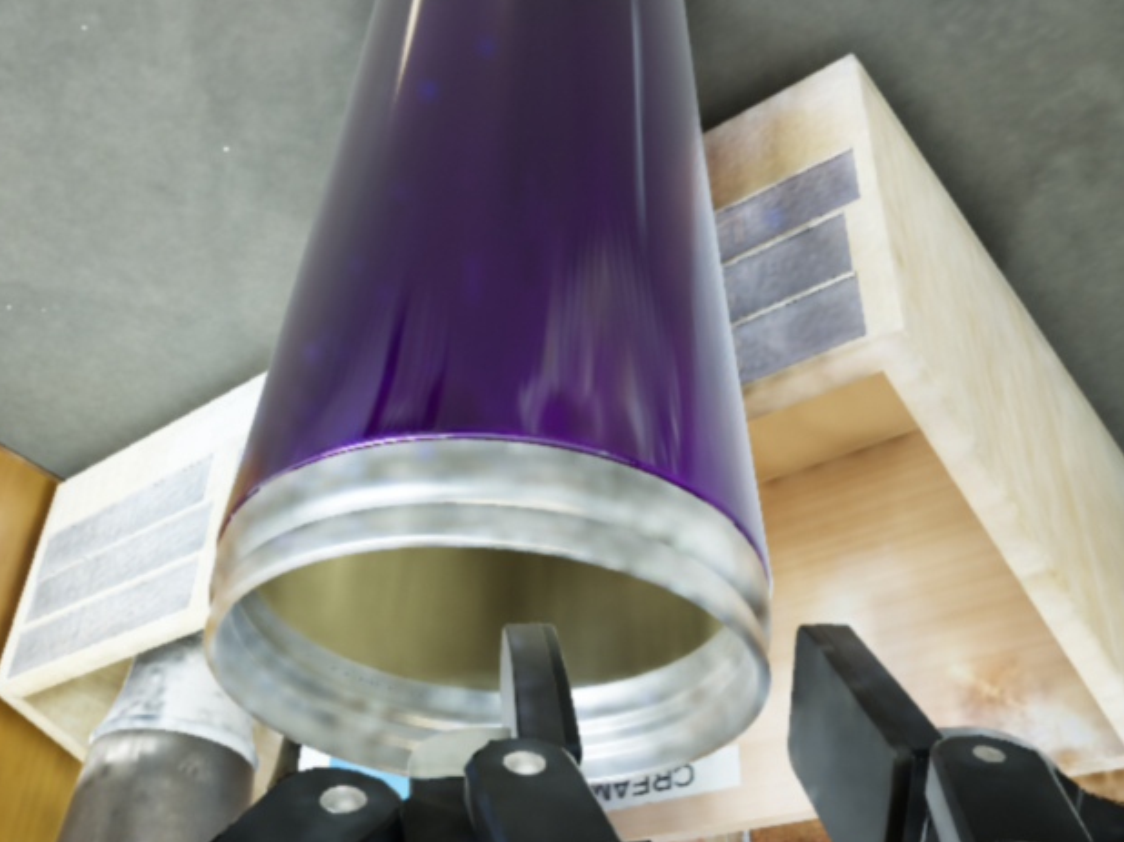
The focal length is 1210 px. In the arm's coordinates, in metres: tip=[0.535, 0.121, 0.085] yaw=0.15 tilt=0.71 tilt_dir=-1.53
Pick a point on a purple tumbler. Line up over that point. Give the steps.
Purple tumbler: at (548, 280)
Going straight down, the gripper lands at: (652, 48)
Gap right in the image ≈ -0.021 m
Gap up in the image ≈ 0.035 m (measured in the arm's xy plane; from this camera angle, the point appears below the landing spot)
Image right, in the arm's axes = (cos(yaw), sin(yaw)) = (cos(0.15), sin(0.15)) = (0.989, 0.149)
Image up, in the arm's axes = (-sin(yaw), cos(yaw)) = (-0.149, 0.989)
Move = gap right × image right + gap up × image up = -0.021 × (0.989, 0.149) + 0.035 × (-0.149, 0.989) = (-0.026, 0.031) m
Goal = tip + move = (0.535, 0.121) + (-0.026, 0.031) = (0.509, 0.152) m
Distance to move = √((-0.026)² + 0.031²) = 0.040 m
Lined up to begin with (within 0.02 m)? 0.040 ≥ 0.02, so no
